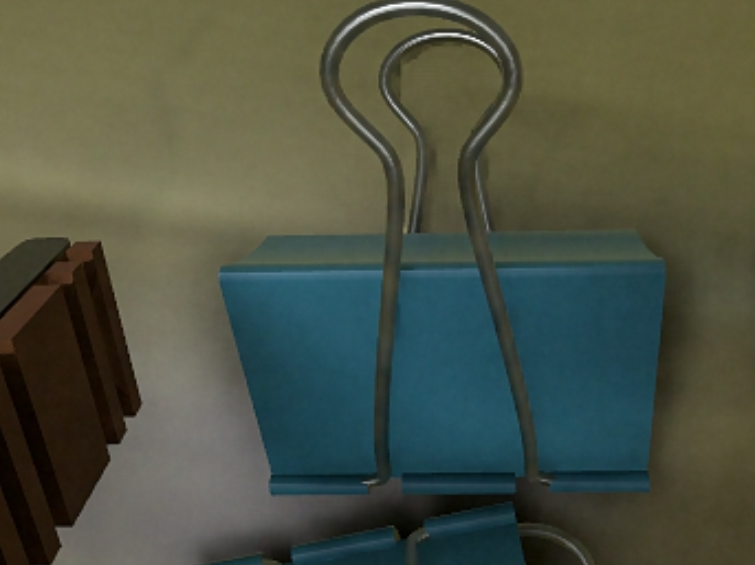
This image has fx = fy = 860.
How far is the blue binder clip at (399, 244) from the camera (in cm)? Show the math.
Physical size ≈ 4.3 cm
Edge pixels: (259, 246), (642, 241)
Size in pixels = √((642 − 259)² + (246 − 241)²) = 383 px
Distance = focal length × physical size / size in pixels = 860 × 4.3 / 383 = 9.7 cm
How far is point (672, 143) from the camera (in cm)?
10.6
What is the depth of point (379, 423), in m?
0.092
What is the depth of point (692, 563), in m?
0.101
